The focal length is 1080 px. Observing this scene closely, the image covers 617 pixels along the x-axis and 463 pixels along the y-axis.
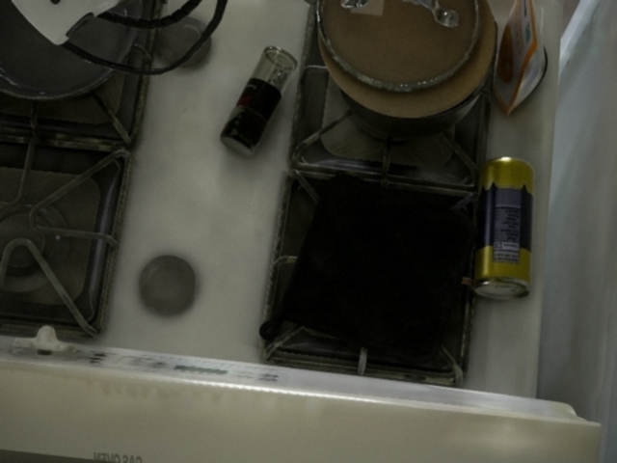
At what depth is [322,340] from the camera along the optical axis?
116.0 centimetres

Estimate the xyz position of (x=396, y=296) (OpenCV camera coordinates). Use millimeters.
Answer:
(91, 67, 1116)

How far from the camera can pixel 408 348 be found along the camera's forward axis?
1099 millimetres

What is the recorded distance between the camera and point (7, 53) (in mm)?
1196

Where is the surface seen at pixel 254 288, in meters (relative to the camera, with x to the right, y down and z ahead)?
(-0.059, 0.062, 1.162)

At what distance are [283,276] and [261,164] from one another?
0.131 meters

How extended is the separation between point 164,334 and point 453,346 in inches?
12.14

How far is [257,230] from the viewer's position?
1.182 metres

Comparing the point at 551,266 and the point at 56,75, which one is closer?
the point at 56,75

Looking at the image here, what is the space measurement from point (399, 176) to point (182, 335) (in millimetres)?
297

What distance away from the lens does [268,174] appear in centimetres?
120.2

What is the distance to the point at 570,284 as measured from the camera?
1.312 meters

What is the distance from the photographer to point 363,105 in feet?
3.583

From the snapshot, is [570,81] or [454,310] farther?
[570,81]

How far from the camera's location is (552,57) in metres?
1.229

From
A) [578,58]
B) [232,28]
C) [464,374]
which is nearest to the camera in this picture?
[464,374]

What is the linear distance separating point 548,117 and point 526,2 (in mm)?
170
